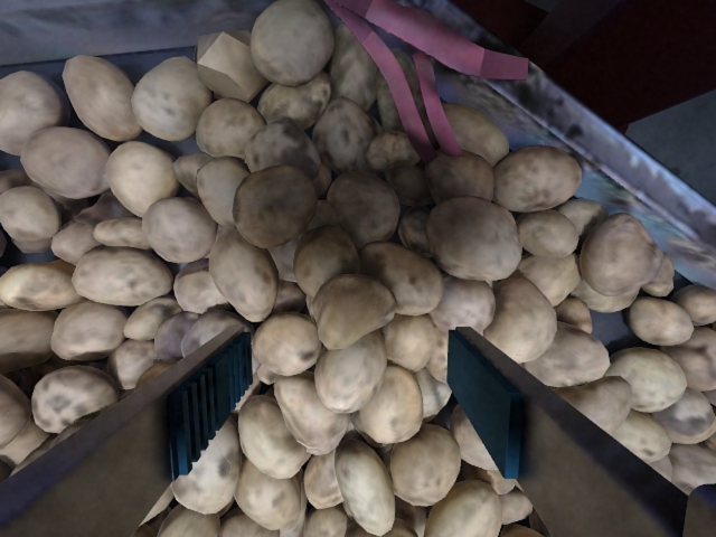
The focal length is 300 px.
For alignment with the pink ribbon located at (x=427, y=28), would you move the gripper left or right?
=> right
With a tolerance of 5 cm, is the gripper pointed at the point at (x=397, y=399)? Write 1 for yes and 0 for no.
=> 0
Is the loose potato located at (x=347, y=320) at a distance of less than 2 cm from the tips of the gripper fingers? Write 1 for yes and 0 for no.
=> 0
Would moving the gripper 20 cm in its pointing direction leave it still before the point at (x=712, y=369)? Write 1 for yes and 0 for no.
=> 0
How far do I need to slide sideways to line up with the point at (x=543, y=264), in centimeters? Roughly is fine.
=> right: 14
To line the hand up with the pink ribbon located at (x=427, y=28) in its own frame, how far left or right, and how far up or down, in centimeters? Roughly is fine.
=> right: 4; up: 15
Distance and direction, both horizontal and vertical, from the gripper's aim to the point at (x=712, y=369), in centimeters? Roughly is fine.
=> right: 28; down: 6
